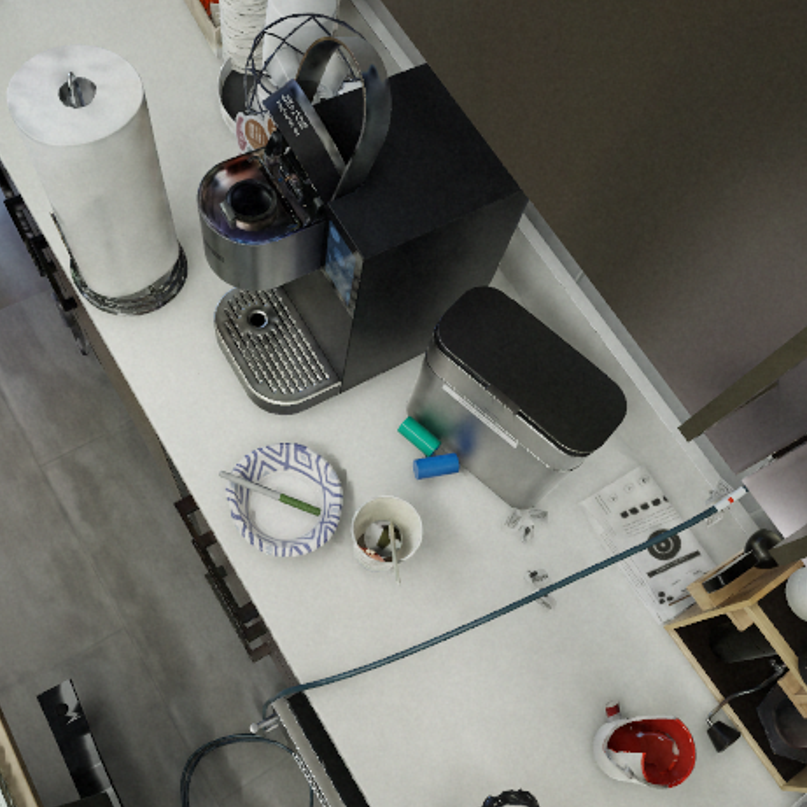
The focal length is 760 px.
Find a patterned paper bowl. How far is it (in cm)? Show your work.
Pixel: (279, 470)
Edge pixels: (270, 444), (300, 554)
Span in pixels = √((300 − 270)² + (554 − 444)²) = 114 px
Physical span ≈ 15.7 cm
Depth = focal length × physical span ÷ span in pixels = 760 × 15.7 ÷ 114 = 104.7 cm
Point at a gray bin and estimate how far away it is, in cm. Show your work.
Pixel: (487, 398)
Edge pixels: (432, 333), (582, 461)
Span in pixels = √((582 − 432)² + (461 − 333)²) = 197 px
Physical span ≈ 23.4 cm
Depth = focal length × physical span ÷ span in pixels = 760 × 23.4 ÷ 197 = 90.3 cm
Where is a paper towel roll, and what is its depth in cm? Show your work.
Pixel: (111, 146)
Edge pixels: (45, 191), (155, 143)
Span in pixels = √((155 − 45)² + (191 − 143)²) = 120 px
Physical span ≈ 13.9 cm
Depth = focal length × physical span ÷ span in pixels = 760 × 13.9 ÷ 120 = 88.0 cm
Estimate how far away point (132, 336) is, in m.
1.101
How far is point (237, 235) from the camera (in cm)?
85.1
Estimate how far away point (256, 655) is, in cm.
157.1
